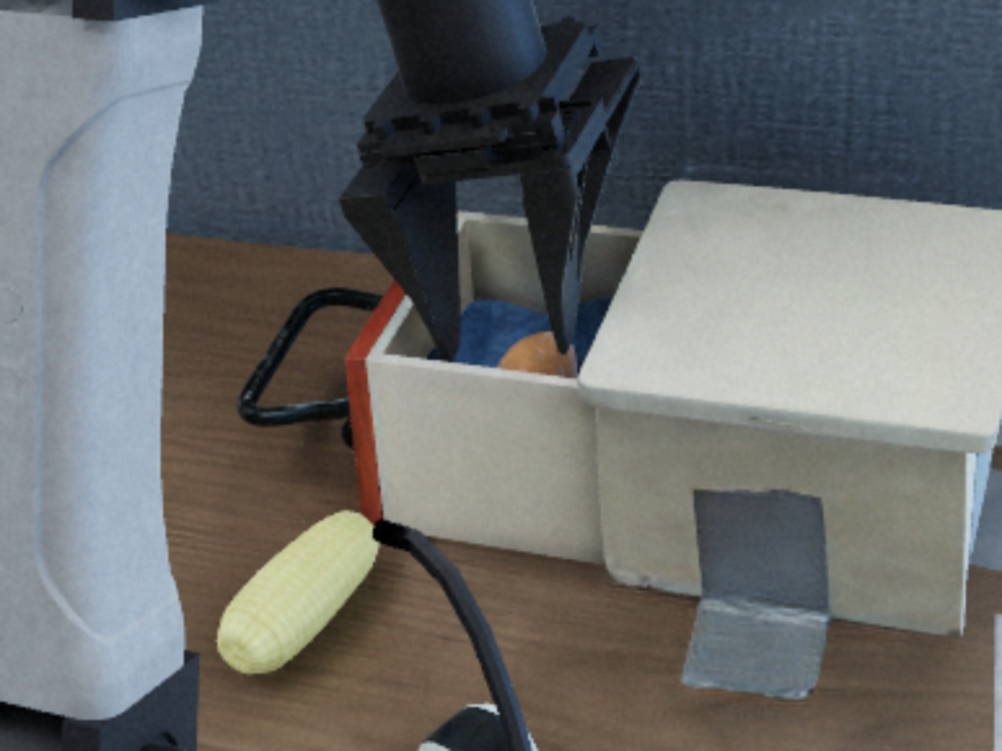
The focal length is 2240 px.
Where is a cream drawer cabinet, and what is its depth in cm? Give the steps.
Pixel: (765, 293)
Endpoints: (585, 359), (999, 427)
Span in pixels = √((999 − 585)² + (427 − 359)²) = 420 px
Physical span ≈ 15.0 cm
Depth = focal length × physical span / span in pixels = 2240 × 15.0 / 420 = 80.0 cm
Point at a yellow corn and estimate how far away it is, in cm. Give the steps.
Pixel: (304, 609)
Endpoints: (268, 562), (327, 621)
Span in pixels = √((327 − 268)² + (621 − 562)²) = 83 px
Physical span ≈ 3.2 cm
Depth = focal length × physical span / span in pixels = 2240 × 3.2 / 83 = 86.4 cm
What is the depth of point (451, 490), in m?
0.91
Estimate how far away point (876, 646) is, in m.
0.84
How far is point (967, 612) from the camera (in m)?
0.85
